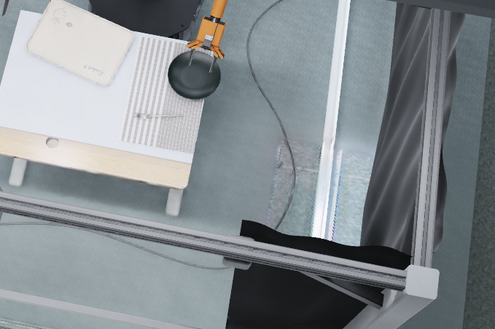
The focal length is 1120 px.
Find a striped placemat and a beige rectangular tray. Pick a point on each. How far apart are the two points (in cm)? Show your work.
Striped placemat: at (157, 88), depth ~ 436.5 cm
Beige rectangular tray: at (84, 43), depth ~ 443.5 cm
Difference across the image ~ 34.0 cm
Depth difference = 443.5 - 436.5 = 7.0 cm
Straight-line distance = sqrt(difference across the image**2 + depth difference**2) = sqrt(34.0**2 + 7.0**2) = 34.7 cm
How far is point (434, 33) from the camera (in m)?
2.829
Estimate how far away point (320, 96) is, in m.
4.999
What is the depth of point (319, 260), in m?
2.630
